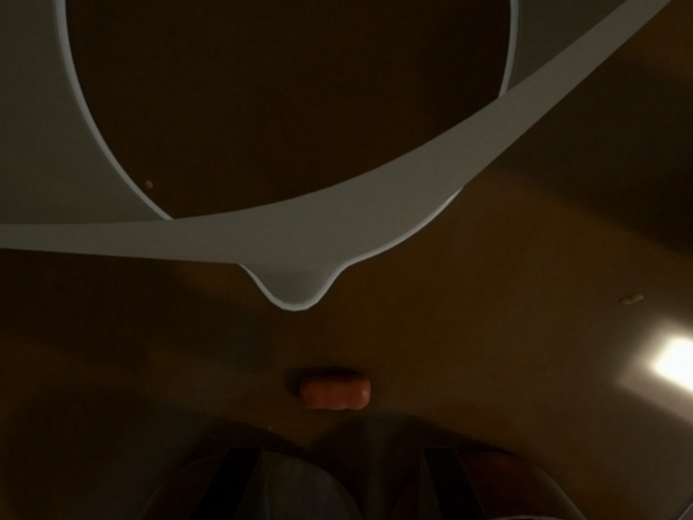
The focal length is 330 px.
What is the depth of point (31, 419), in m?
0.123
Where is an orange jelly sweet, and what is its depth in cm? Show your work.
Position in the image: (339, 386)
Edges: (300, 392), (370, 392)
Span in pixels = 370 - 300 = 70 px
Physical span ≈ 2.3 cm
Depth = focal length · physical span / span in pixels = 330 · 2.3 / 70 = 10.8 cm
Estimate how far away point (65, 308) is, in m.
0.114
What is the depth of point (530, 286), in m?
0.111
